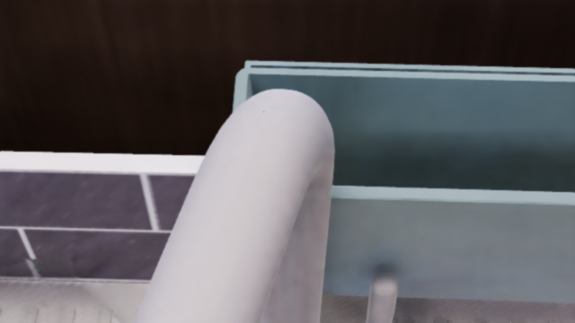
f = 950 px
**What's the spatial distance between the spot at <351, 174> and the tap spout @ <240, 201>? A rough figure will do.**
7 inches

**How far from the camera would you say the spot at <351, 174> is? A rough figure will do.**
15 inches

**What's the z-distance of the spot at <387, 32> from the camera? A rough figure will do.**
21 inches

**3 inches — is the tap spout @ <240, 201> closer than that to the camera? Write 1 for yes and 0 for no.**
0

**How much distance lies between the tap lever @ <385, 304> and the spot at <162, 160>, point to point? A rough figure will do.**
4 inches

